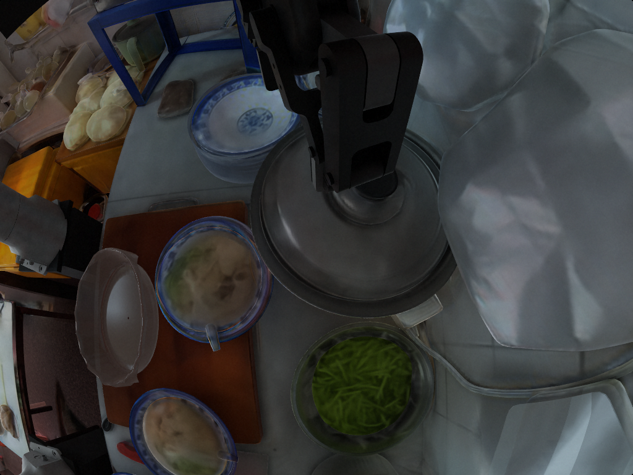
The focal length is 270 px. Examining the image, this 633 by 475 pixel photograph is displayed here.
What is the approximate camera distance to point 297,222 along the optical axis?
0.756 feet

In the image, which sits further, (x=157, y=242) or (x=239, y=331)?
(x=157, y=242)

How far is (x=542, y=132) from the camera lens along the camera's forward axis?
0.105 meters

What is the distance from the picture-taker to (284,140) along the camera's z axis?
285mm

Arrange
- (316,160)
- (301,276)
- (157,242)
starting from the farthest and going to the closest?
1. (157,242)
2. (301,276)
3. (316,160)

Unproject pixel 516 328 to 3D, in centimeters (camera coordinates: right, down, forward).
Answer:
(12.6, 5.7, 13.2)

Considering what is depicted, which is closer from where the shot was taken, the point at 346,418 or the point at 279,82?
the point at 279,82

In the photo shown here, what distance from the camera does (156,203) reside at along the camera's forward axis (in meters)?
0.440

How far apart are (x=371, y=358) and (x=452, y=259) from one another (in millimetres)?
195

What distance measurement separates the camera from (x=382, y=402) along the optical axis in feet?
1.131

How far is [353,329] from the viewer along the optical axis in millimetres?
358

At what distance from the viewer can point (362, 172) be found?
0.096 meters

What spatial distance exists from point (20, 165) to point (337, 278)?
127.3 cm

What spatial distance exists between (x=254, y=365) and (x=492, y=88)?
438mm

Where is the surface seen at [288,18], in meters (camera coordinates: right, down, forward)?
(-0.009, -0.068, 0.065)

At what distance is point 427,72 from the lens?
19.6 centimetres

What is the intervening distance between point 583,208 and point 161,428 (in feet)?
1.609
